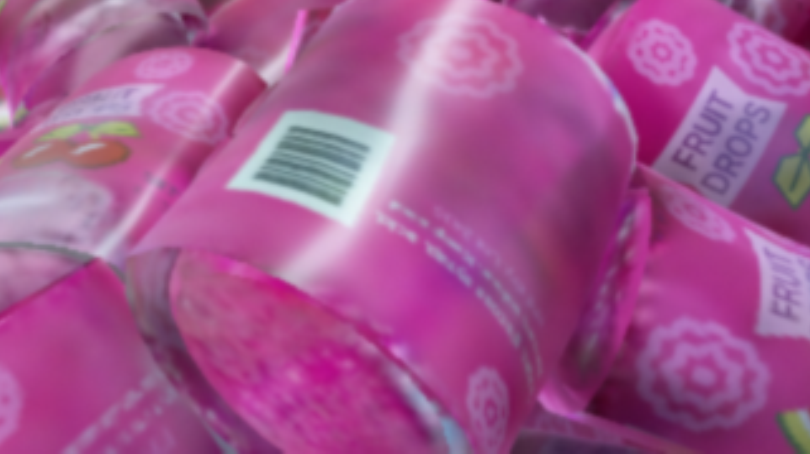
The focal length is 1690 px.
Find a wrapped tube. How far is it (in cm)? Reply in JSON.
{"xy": [457, 301], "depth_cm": 17.1}
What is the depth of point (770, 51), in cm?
24.3
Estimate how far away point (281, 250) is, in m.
0.165
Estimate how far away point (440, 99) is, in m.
0.198
